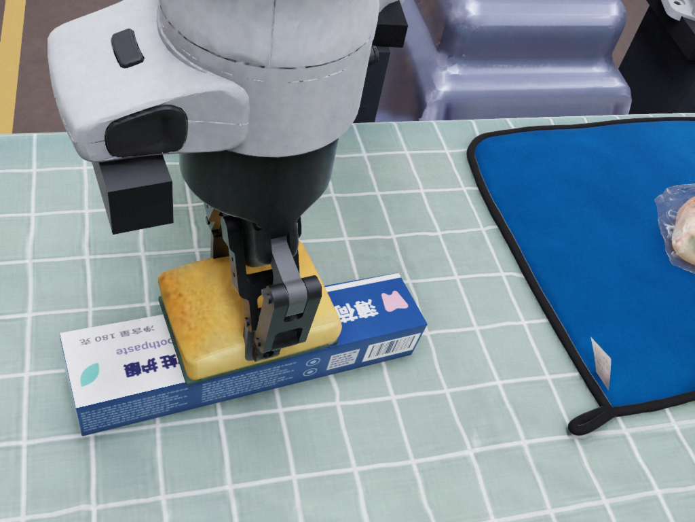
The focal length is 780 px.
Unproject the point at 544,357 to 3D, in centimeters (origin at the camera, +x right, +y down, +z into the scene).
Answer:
(14.3, 7.0, 56.5)

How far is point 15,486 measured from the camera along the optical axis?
44.7cm

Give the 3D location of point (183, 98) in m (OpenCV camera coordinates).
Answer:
(-0.062, -0.061, 0.293)

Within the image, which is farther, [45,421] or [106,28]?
[45,421]

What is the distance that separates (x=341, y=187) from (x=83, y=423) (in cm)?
28.8

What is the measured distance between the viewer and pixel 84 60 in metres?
0.306

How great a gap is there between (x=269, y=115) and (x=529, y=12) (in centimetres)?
61.3

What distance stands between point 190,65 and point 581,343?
1.261 feet

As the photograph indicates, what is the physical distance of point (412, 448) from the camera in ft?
1.645

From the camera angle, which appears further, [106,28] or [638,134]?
[638,134]

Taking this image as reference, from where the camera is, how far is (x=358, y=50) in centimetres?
30.4

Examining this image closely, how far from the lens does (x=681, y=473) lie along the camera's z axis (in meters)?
0.519

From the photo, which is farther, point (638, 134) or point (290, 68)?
point (638, 134)

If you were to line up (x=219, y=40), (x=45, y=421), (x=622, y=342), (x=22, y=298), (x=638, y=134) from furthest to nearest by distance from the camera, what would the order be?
(x=638, y=134) > (x=622, y=342) > (x=22, y=298) > (x=45, y=421) > (x=219, y=40)

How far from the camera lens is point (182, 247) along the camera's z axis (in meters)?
0.580

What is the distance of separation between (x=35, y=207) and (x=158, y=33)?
0.322 m

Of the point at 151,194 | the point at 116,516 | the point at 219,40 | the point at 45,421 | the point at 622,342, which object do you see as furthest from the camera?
the point at 622,342

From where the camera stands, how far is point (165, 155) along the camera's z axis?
25.24 inches

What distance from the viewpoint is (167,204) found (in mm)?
317

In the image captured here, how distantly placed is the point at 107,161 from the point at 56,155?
1.143 feet

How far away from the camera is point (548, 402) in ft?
1.769

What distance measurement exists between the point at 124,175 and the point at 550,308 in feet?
1.240

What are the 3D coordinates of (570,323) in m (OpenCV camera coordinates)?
(0.167, 0.047, 0.583)
